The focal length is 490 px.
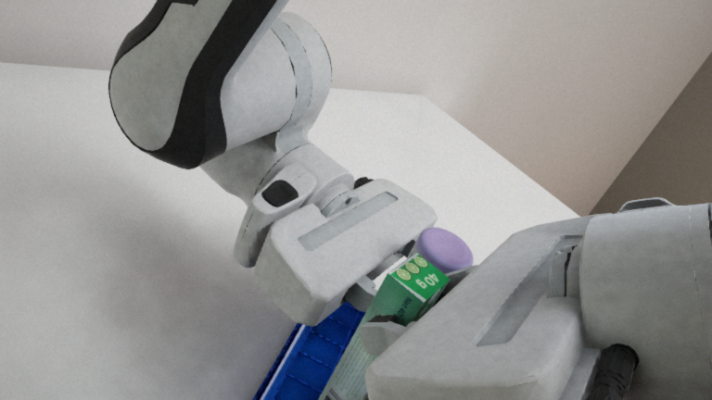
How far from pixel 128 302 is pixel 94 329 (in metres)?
0.041

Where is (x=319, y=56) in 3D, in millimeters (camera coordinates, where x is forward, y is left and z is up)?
(398, 30, 118)

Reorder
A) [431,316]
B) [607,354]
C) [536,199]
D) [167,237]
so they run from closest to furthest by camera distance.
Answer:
1. [607,354]
2. [431,316]
3. [167,237]
4. [536,199]

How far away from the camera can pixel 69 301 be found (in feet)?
1.441

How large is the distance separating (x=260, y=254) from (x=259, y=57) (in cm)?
14.6

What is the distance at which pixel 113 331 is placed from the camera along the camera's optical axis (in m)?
0.430

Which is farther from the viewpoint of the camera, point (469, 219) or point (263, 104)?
point (469, 219)

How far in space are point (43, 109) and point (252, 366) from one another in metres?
0.478

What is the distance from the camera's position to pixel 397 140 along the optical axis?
3.278 ft

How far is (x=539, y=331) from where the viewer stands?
0.187 metres

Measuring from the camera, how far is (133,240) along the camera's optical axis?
1.724 feet

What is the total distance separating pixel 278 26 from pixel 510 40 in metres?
1.154

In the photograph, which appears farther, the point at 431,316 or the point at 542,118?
the point at 542,118

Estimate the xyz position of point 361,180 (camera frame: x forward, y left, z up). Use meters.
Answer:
(0.504, -0.005, 0.021)

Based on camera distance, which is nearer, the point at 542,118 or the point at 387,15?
the point at 387,15

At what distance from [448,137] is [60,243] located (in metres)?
0.829

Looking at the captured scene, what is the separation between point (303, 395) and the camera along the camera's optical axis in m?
0.359

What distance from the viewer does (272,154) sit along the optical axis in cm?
42.2

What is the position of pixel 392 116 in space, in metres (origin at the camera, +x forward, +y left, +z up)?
(1.102, -0.083, 0.190)

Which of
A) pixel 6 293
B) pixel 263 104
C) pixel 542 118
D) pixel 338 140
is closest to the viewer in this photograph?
pixel 263 104

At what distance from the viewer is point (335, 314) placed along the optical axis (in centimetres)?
43.7

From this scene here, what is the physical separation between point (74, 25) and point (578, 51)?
147.9 centimetres

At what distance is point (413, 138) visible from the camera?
103.7 cm
